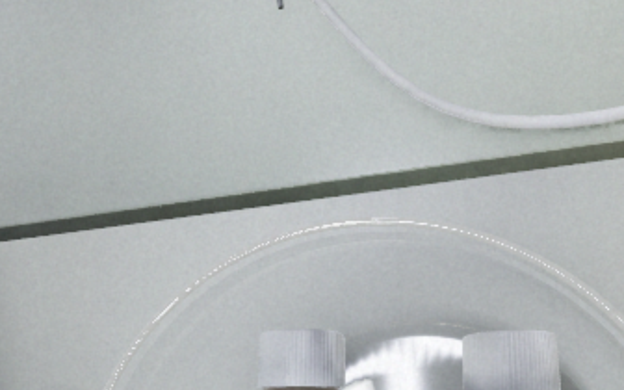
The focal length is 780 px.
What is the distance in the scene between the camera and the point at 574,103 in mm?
224

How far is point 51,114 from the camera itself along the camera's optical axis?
276 millimetres

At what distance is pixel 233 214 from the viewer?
0.805ft

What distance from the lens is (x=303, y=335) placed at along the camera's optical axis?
0.180 m

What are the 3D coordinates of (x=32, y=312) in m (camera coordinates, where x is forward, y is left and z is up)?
(0.256, 0.091, -0.039)

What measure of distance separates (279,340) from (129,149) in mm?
109

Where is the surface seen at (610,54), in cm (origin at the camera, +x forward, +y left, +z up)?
(22.5, -8.6, 4.0)

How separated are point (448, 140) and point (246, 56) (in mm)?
74

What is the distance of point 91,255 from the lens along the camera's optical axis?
25.6cm

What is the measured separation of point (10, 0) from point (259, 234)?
0.448ft

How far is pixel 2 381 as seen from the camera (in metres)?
0.252

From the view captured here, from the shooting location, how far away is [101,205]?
260 mm

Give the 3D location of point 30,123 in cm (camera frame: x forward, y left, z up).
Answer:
(27.7, 9.8, 2.5)

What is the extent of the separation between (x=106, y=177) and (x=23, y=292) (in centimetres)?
4.7

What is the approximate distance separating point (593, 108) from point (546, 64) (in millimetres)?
19

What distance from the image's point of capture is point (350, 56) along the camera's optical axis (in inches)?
9.80

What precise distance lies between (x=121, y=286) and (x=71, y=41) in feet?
0.303

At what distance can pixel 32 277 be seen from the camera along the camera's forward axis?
0.260 metres
